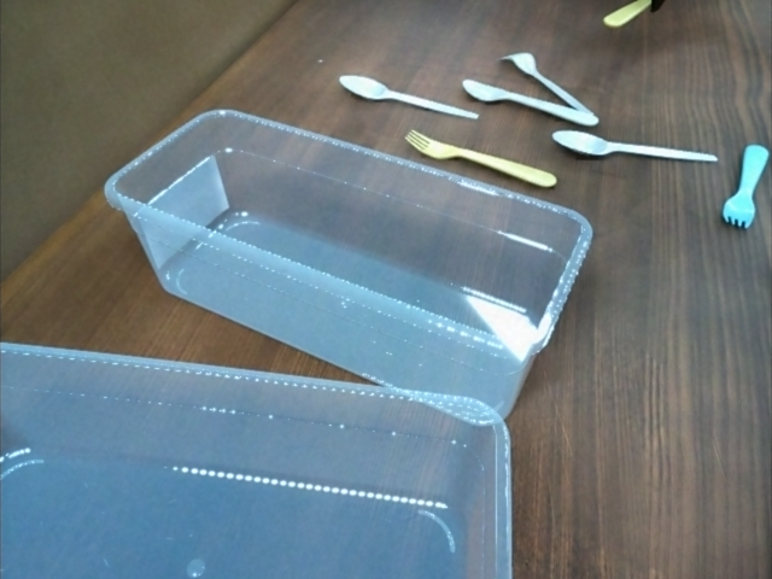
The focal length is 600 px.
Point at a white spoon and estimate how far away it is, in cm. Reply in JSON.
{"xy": [594, 146], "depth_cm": 61.9}
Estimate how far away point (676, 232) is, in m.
0.53
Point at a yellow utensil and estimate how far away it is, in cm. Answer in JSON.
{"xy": [613, 21], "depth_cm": 64.2}
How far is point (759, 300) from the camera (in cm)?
47.1
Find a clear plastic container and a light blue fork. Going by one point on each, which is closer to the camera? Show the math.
Clear plastic container: at (257, 196), depth ≈ 52.7 cm
Light blue fork: at (756, 161), depth ≈ 59.0 cm
Comparison: 52.7 < 59.0
Closer: clear plastic container
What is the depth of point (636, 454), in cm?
37.9
